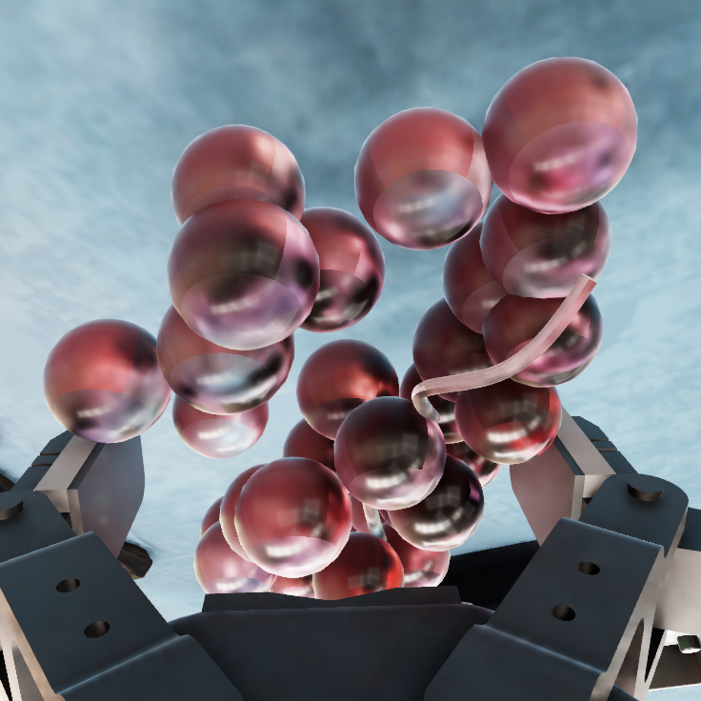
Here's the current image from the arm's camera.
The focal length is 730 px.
How far is the surface at (667, 282) from me, looking through this camera? Give it in cm.
Answer:
About 22.0 cm.
Tell me by how much the surface at (470, 563) is farther from the camera than the surface at (496, 441). Give it in cm.
Answer:
Just about 27.5 cm.
depth from camera for the surface at (283, 417)
Give it in cm.
Answer:
Somewhere near 27.5 cm.
depth from camera for the surface at (575, 143)
Give it in cm.
Answer:
Depth: 8.7 cm.
Kindly provide the distance between the surface at (575, 143) and the surface at (496, 441). Give it in cm.
Answer:
They're about 5.3 cm apart.
What is the depth value of the surface at (233, 130)? Give it in cm.
Answer:
I'd estimate 9.7 cm.
How far apart are the surface at (233, 130) and the surface at (667, 282) in real space, point to point? Give it in cm.
Answer:
It's about 16.5 cm.
Guess how far the surface at (128, 415) is from the lens. Give it in cm.
Answer:
Looks like 11.4 cm.
